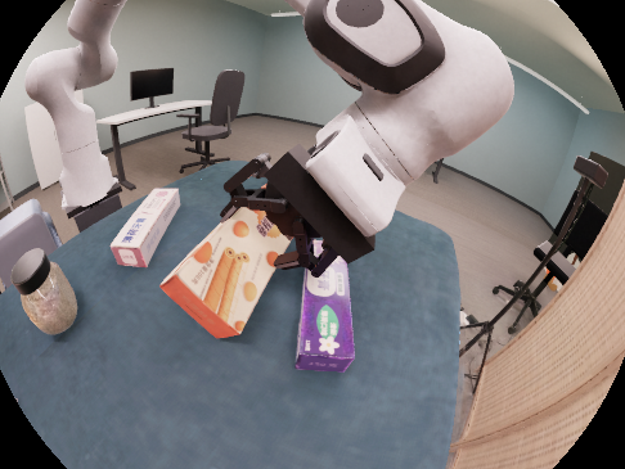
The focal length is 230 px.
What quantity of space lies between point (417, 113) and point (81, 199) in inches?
26.23

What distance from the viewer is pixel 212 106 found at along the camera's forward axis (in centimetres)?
171.7

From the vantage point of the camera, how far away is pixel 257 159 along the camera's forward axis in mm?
216

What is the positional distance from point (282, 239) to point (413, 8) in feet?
1.018

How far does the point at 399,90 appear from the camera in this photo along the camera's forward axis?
0.130m

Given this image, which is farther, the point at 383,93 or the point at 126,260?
the point at 126,260

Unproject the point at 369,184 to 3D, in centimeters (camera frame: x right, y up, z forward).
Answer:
(3.5, 3.1, 13.9)

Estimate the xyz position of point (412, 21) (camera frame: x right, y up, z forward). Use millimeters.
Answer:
(63, 134, 93)

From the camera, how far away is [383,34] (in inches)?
4.08

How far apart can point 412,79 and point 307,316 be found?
238mm

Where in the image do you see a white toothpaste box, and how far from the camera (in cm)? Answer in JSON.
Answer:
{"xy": [136, 252], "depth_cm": 27.7}

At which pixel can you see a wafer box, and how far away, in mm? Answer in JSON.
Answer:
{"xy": [225, 301], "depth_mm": 217}

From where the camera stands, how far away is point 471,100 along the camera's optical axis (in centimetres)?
11.6

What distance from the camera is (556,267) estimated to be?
0.916 meters

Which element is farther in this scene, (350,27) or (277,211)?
(277,211)

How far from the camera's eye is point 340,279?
0.965ft

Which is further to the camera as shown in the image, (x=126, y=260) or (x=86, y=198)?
(x=86, y=198)

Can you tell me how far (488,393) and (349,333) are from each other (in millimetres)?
1068

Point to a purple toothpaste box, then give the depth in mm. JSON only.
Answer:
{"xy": [329, 296], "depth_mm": 269}

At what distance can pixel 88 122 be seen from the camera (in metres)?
0.305
